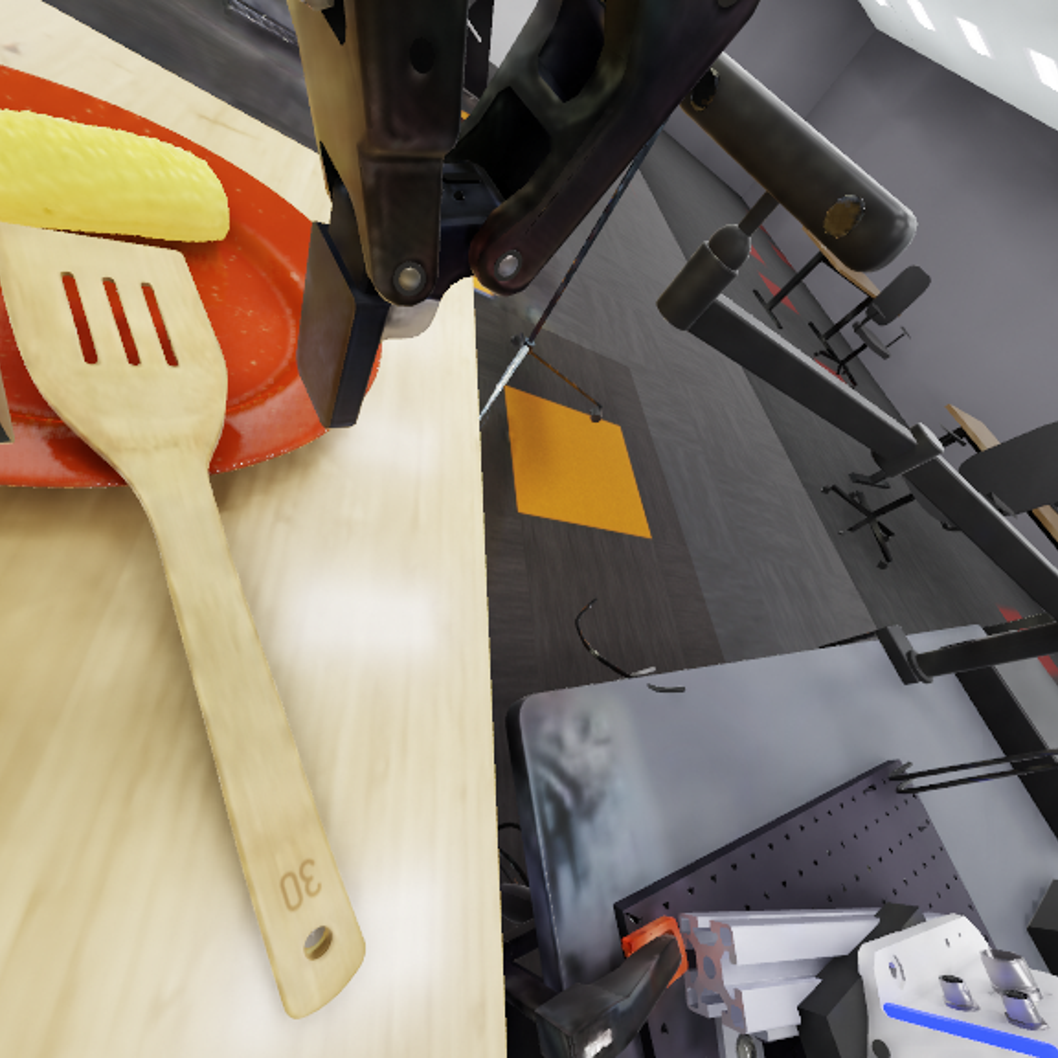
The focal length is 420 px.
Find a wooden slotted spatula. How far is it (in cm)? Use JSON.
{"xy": [285, 877], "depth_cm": 13.4}
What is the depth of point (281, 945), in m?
0.128
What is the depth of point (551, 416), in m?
1.771
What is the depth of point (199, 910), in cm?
13.1
